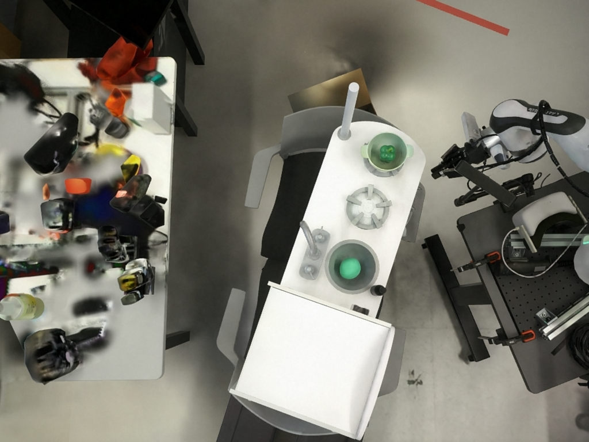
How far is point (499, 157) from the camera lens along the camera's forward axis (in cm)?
139.3

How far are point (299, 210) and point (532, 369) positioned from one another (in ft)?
3.21

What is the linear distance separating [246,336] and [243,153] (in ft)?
2.91

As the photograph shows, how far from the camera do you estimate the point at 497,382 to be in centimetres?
228.2

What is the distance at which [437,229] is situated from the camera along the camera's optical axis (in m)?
2.40

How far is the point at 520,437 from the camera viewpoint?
7.359ft

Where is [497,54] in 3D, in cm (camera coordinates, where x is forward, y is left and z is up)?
(254.0, -103.9, 85.3)

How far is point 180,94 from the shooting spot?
242.5 centimetres

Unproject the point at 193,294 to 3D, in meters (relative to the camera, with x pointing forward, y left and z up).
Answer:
(2.360, 0.481, -0.352)

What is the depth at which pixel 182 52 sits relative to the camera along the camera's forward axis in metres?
2.47

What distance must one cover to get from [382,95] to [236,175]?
842 millimetres

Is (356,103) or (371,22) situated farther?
(371,22)

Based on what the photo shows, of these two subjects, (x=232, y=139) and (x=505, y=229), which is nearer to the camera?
(x=505, y=229)

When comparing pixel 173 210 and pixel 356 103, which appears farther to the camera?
pixel 173 210

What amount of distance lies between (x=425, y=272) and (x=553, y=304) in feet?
2.64

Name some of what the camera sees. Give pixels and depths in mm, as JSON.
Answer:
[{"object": "light green bowl", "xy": [389, 138], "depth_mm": 1505}, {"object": "white cabinet", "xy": [383, 362], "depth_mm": 1045}, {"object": "tap spout", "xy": [306, 229], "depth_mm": 1355}]

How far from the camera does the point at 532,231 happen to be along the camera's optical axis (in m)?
1.50

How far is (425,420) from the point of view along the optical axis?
225.9 centimetres
